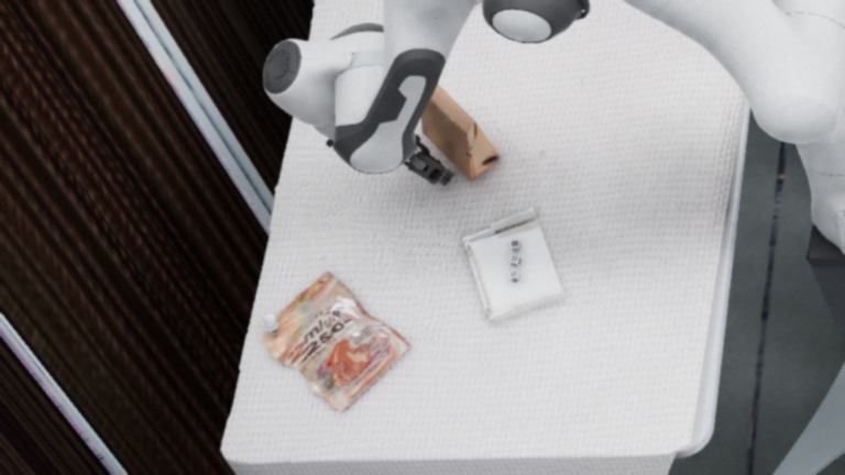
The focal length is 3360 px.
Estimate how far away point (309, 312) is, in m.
4.286
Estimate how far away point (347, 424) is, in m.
4.188
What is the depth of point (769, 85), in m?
3.763
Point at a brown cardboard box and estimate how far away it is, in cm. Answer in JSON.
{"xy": [459, 135], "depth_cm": 428.8}
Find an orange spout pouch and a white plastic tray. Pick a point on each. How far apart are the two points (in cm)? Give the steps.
Orange spout pouch: pixel (324, 351), depth ≈ 424.6 cm
White plastic tray: pixel (534, 288), depth ≈ 420.6 cm
Difference across the image ≈ 27.6 cm
Depth difference = 424.6 - 420.6 = 4.0 cm
Distance = √(difference across the image² + depth difference²) = √(27.6² + 4.0²) = 27.9 cm
